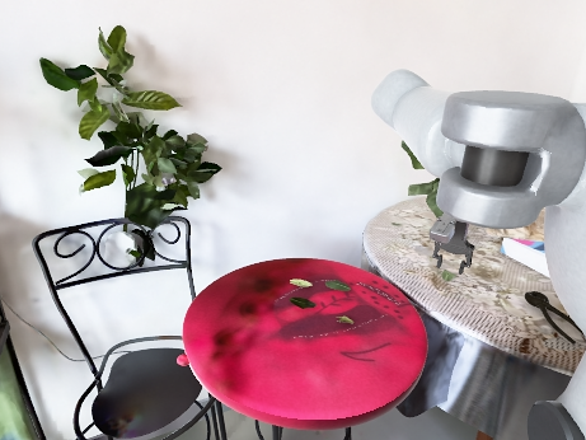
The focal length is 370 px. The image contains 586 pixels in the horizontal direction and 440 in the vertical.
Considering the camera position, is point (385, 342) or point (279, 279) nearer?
point (385, 342)

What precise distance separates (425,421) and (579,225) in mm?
1415

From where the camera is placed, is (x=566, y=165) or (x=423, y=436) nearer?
(x=566, y=165)

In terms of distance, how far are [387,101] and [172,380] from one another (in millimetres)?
912

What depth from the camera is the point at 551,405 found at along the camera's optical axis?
517 millimetres

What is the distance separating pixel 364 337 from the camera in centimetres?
75.1

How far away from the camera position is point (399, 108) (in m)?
0.568

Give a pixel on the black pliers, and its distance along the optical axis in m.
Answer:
[531, 296], 0.857 m

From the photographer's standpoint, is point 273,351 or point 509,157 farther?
point 273,351

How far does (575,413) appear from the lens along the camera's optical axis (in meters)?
0.490

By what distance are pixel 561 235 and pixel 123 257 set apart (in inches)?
42.37

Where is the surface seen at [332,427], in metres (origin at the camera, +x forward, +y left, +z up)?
(0.592, -0.062, -0.331)

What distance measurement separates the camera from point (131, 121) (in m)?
1.018

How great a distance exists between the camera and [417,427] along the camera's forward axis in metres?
1.486

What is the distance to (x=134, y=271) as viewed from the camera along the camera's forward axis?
111.2cm

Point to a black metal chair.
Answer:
(159, 385)

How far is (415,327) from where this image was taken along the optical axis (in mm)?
783

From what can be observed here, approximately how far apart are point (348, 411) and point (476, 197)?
0.405 metres

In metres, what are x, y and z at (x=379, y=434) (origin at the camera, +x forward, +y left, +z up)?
(1.456, -0.334, -0.836)
